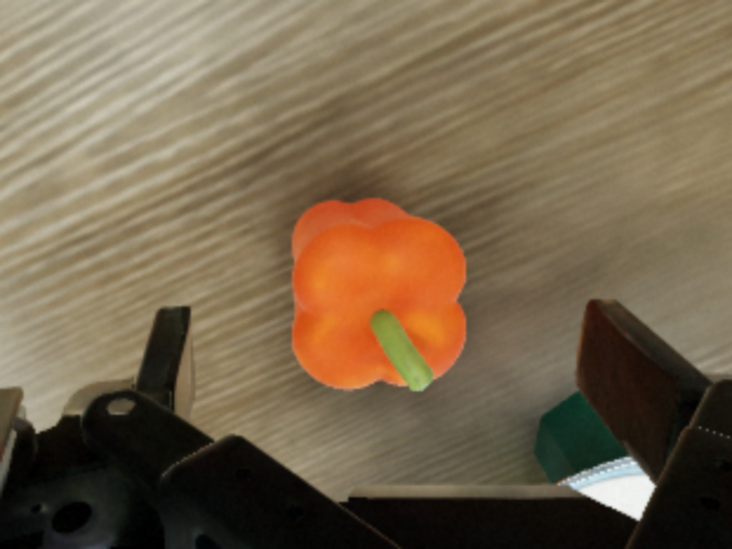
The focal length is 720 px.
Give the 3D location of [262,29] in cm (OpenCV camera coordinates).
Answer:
(-3.0, -7.1, 20.3)

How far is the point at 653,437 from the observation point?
0.462ft

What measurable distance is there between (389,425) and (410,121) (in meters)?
0.107

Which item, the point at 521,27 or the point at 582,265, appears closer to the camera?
the point at 521,27

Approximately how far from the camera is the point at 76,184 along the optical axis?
212 millimetres

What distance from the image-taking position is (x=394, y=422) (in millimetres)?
259

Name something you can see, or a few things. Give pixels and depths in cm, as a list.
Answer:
- bell pepper [366, 279]: 17.4 cm

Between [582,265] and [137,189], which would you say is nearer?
[137,189]

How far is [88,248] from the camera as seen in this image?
0.220 metres

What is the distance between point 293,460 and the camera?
0.260 m

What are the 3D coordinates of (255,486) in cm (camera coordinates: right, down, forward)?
(-1.4, 2.6, 8.9)

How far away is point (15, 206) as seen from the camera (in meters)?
0.212

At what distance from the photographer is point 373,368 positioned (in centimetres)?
18.4

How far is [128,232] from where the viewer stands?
220 millimetres

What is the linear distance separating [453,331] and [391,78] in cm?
7.9

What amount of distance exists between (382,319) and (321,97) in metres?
0.076

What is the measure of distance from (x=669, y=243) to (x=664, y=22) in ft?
0.230
